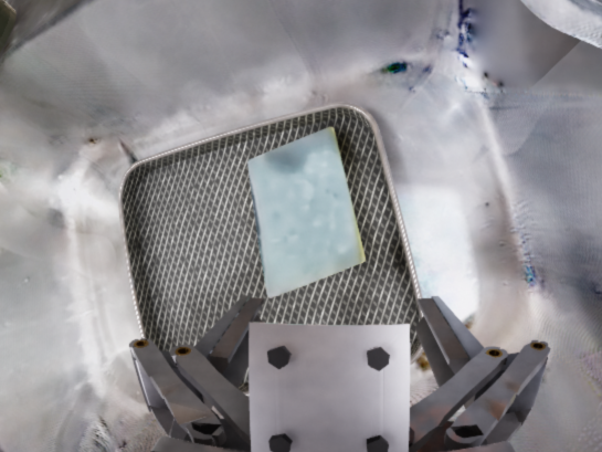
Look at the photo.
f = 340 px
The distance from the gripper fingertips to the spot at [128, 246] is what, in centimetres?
About 21.5 cm.
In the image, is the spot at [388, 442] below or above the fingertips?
Below.
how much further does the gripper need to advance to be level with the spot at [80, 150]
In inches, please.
About 3.6 in.
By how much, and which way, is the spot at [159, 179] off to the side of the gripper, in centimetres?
18.0 cm left.
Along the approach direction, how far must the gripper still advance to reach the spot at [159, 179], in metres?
About 0.118 m.
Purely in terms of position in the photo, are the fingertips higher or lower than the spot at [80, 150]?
Lower.
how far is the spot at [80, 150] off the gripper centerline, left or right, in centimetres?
26.6 cm left.
